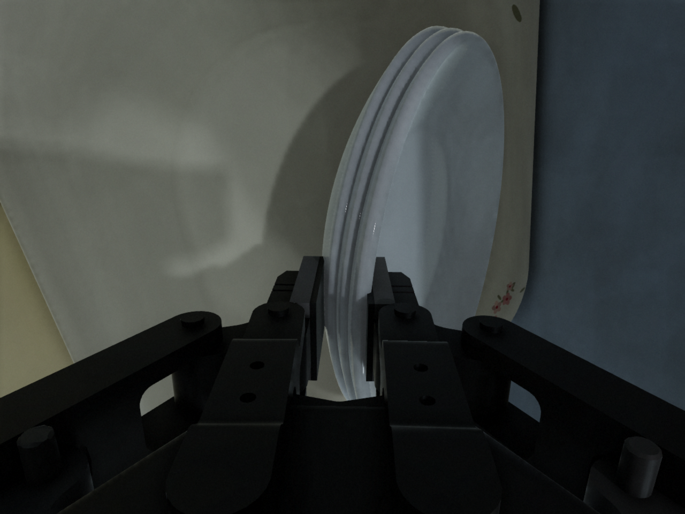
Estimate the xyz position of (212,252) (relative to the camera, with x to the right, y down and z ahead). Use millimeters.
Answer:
(-51, -2, 196)

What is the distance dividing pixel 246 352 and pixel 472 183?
0.178 metres

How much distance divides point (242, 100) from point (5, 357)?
135mm

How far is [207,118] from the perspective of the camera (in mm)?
180

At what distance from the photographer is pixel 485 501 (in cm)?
5.4

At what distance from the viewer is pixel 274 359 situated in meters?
0.086

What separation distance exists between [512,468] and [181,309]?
0.143m

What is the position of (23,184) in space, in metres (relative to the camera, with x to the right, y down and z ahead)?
(-0.086, -0.020, 0.135)

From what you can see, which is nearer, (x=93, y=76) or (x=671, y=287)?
(x=93, y=76)

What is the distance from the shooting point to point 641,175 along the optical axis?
23.8cm

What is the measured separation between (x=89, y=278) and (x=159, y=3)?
0.085 m

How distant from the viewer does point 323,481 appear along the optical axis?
0.068 meters

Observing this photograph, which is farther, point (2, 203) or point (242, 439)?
point (2, 203)

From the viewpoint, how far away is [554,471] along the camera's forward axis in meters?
0.092

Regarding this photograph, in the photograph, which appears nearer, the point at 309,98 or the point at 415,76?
the point at 415,76

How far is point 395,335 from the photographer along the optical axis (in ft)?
0.342

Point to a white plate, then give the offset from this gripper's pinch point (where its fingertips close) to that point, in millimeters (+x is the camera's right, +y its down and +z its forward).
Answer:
(365, 116), offset (6, -50, -14)

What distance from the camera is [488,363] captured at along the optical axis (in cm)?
10.2
